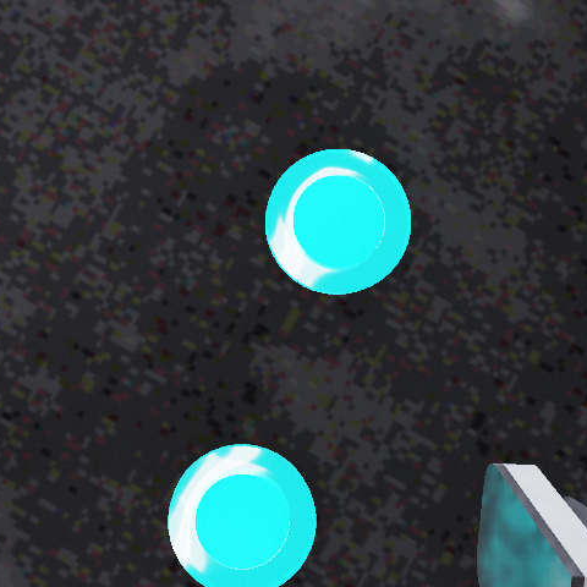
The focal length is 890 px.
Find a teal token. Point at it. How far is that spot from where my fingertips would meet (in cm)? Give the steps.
Where the fingertips would meet: pixel (220, 492), depth: about 15.2 cm
Teal token: pixel (246, 516), depth: about 17.1 cm
Forward = object depth - fingertip depth = 17.1 - 15.2 = 1.9 cm
Right of the fingertips: about 0.5 cm
Down from the fingertips: about 0.9 cm
Total distance = sqrt(forward^2 + right^2 + down^2) = sqrt(1.9^2 + 0.5^2 + 0.9^2) = 2.2 cm
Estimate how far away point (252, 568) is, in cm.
17.1
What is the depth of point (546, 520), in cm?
12.2
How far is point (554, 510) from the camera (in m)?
0.12
